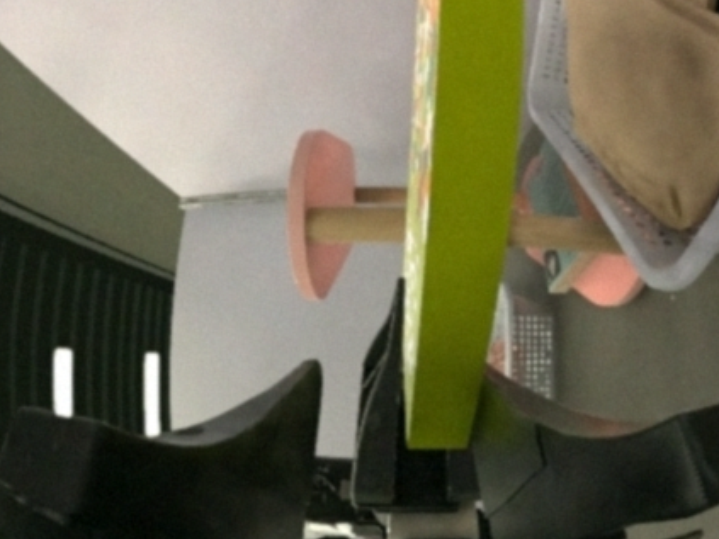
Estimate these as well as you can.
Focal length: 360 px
<question>Check the distance from my fingertips to the grey basket @ column 687, row 262. (in centimeters)</question>
<answer>17.4 centimetres</answer>
<question>Are the gripper fingertips closer than 9 centimetres to the pink tiered shelf @ column 313, row 225? Reply YES or NO.</question>
<answer>NO</answer>
<question>am i left of the beige folded cloth @ column 680, row 68
Reply YES or NO.</question>
<answer>YES</answer>
<question>What is the depth gap between the gripper fingertips and the beige folded cloth @ column 680, row 68, along the approach direction only, in centimeters?</question>
<answer>11.2 centimetres</answer>
